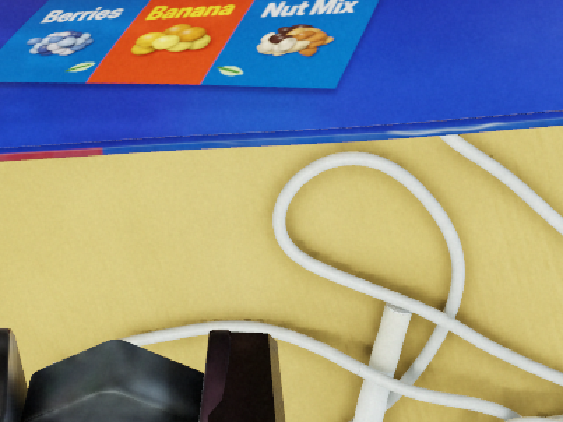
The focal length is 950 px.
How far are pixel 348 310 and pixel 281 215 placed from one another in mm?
65

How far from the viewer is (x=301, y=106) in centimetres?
18.8

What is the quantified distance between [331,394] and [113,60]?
12.94 inches

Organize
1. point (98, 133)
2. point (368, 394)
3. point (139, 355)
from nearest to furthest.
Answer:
point (139, 355)
point (98, 133)
point (368, 394)

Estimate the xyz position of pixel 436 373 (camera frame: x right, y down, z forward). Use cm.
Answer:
(7.8, 8.1, 49.1)

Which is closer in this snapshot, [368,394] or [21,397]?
[21,397]

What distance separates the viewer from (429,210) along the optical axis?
44.1cm

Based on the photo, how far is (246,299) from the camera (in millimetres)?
474

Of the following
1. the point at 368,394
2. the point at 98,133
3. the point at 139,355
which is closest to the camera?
the point at 139,355

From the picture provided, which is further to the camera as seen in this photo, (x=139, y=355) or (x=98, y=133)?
(x=98, y=133)

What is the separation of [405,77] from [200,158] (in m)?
0.256

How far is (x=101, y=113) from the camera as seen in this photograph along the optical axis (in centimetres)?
19.1

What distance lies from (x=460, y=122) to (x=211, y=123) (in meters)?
0.048

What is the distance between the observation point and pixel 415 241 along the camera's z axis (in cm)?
45.6

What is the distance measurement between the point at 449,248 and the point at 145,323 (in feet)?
0.508

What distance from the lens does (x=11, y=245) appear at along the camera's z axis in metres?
0.463

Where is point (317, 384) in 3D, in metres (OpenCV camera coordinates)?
(0.018, 0.089, 0.497)

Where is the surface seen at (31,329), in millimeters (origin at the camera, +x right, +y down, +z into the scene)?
(-128, 60, 486)

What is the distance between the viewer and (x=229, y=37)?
0.204 meters

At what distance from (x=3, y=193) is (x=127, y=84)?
0.274 m

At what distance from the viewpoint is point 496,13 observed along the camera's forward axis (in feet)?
0.660

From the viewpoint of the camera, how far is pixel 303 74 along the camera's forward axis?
194 mm
